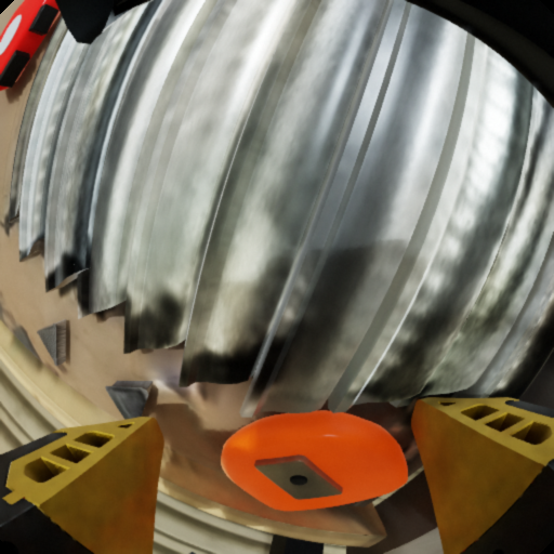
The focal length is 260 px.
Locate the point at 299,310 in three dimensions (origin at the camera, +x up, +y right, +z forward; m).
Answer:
(-0.009, 0.006, 0.071)

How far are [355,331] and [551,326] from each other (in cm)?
7.9

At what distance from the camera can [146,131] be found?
0.063m

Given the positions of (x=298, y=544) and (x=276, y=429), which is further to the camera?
(x=298, y=544)

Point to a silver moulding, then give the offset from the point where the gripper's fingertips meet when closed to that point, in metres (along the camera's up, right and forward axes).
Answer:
[302, 115], offset (0.093, 0.002, -0.025)

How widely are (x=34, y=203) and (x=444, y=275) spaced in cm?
15.0

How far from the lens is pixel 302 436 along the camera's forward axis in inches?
3.09

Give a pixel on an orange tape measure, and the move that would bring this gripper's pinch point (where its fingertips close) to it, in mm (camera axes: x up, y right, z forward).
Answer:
(302, 449), offset (-8, 5, -3)

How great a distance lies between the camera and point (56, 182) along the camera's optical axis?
6.9cm

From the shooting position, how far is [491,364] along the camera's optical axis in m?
0.069

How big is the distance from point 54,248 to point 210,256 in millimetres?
71

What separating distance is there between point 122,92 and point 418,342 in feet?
0.404

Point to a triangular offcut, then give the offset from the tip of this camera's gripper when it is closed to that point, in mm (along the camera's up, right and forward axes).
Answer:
(126, 403), offset (-10, -79, 24)

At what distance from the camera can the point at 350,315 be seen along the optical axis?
0.068 metres

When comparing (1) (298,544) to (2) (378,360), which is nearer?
(2) (378,360)

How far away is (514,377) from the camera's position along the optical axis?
0.213 feet

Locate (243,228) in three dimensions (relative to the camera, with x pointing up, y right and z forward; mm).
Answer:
(13, -9, 69)

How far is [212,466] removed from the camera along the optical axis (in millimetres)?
122

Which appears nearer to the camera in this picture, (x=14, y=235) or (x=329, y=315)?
(x=329, y=315)

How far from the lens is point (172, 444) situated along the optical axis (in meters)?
0.122
